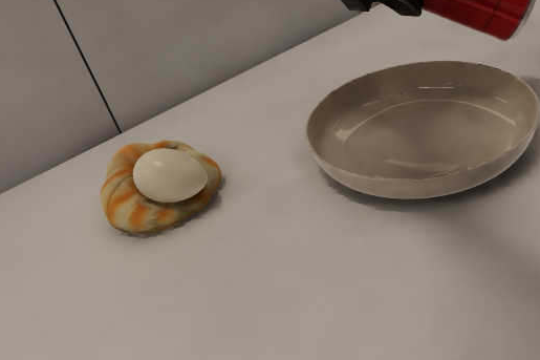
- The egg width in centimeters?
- ~6.0 cm.
